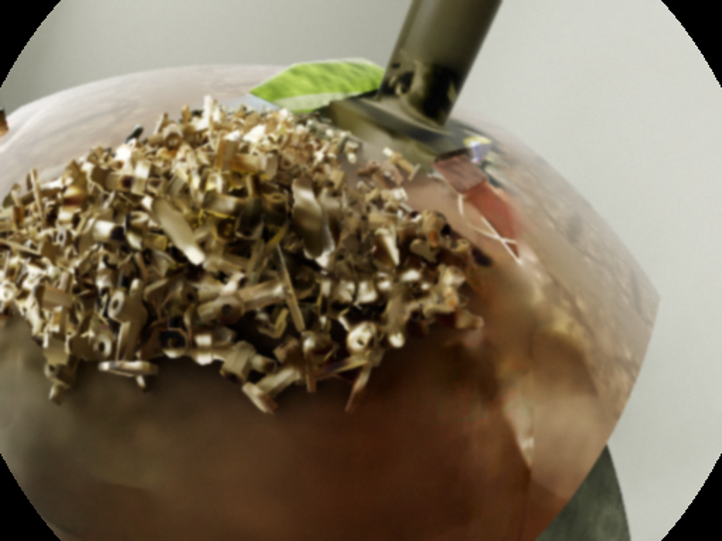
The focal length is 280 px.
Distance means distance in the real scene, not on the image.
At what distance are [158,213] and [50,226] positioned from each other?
0.12m

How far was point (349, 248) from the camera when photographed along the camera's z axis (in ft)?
0.59

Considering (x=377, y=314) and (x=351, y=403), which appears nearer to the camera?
(x=351, y=403)

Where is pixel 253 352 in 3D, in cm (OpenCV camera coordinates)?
(-5.4, 4.1, 12.9)

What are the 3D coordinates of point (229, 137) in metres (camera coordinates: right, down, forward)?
(-0.101, -0.102, 0.180)

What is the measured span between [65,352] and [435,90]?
1.658 ft

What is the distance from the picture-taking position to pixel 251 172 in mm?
148

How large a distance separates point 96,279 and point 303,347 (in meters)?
0.13

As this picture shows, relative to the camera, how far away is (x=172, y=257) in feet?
0.42

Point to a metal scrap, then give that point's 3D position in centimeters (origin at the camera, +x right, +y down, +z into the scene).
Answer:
[246,216], at (-5.6, -2.7, 12.7)

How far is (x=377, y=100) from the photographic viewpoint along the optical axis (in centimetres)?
42.6

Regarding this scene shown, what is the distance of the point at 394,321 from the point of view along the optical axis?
0.16 m

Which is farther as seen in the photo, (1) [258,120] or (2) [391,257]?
(1) [258,120]

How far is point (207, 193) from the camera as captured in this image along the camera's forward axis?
0.12m

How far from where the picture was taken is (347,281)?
16.3 cm

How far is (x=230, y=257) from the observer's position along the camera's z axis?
0.14m

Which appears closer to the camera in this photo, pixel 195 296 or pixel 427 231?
pixel 195 296

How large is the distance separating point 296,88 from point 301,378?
1.254 feet
